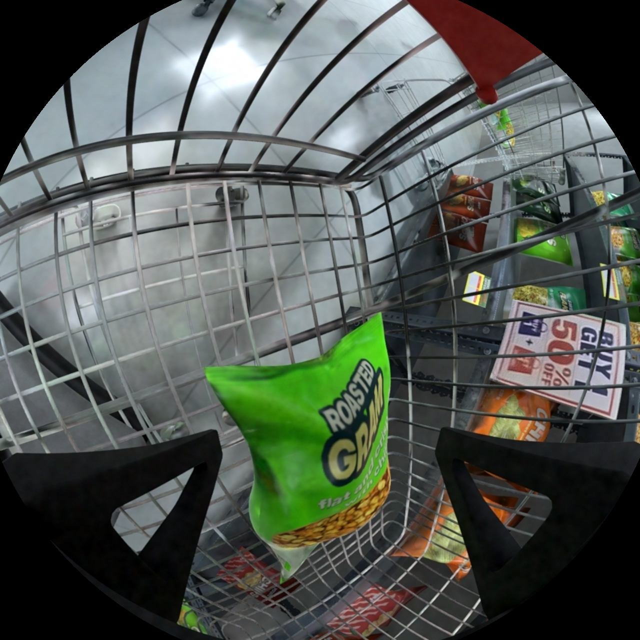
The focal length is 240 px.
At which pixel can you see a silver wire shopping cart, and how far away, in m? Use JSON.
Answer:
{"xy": [268, 175], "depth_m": 0.140}

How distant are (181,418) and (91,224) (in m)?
0.131

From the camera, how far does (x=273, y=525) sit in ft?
0.336

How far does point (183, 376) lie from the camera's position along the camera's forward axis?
0.437 ft

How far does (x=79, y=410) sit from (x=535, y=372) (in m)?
0.815

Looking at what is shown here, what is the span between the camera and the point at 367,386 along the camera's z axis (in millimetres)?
141

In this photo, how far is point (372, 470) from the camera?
0.427 feet

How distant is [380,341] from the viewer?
0.616ft

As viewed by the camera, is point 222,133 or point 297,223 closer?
point 222,133

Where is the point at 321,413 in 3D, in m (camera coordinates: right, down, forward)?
(0.001, 0.046, 0.112)

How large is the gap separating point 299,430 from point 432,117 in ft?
0.691

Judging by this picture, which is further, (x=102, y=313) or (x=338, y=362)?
(x=338, y=362)

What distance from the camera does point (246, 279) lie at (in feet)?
1.498

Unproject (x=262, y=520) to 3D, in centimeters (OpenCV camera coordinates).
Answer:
(-3.4, 12.0, 10.6)

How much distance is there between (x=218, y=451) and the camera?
0.081m

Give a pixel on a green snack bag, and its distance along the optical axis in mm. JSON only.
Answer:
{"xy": [321, 459], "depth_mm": 109}

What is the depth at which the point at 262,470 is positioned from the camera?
10.4 cm

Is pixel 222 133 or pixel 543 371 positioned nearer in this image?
pixel 222 133

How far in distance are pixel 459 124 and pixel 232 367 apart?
236 millimetres
